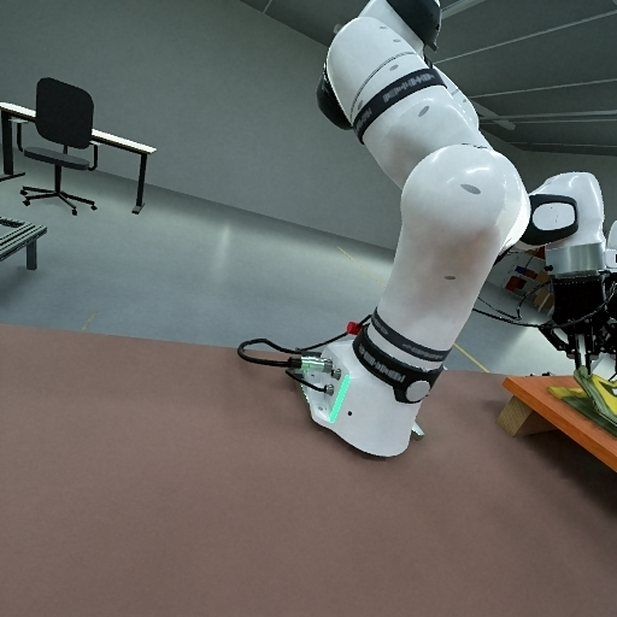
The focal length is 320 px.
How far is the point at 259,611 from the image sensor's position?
0.267 meters

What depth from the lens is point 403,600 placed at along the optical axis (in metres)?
0.308

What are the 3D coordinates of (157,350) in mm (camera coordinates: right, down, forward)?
(-247, 68, 529)

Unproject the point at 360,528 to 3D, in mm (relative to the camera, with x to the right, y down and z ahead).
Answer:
(58, 245, 360)

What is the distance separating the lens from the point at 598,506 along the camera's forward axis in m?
0.519

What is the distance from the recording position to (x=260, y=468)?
39.0cm

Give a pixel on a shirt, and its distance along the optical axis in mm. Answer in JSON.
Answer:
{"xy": [587, 401], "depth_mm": 622}

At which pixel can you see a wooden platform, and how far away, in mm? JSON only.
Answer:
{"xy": [529, 391], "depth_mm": 594}

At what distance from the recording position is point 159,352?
1.723 ft

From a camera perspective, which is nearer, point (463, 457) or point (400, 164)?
point (400, 164)

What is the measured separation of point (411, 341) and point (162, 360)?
376mm

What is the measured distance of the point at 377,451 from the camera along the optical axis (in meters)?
0.445

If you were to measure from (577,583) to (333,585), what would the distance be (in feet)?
1.030

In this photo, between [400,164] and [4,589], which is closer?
[4,589]

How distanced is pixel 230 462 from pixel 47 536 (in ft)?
0.558

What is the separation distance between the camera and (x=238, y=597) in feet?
0.890

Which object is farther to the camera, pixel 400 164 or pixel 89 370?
pixel 89 370

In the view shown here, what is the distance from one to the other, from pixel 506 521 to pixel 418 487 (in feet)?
0.407

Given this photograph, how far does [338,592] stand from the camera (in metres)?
0.297
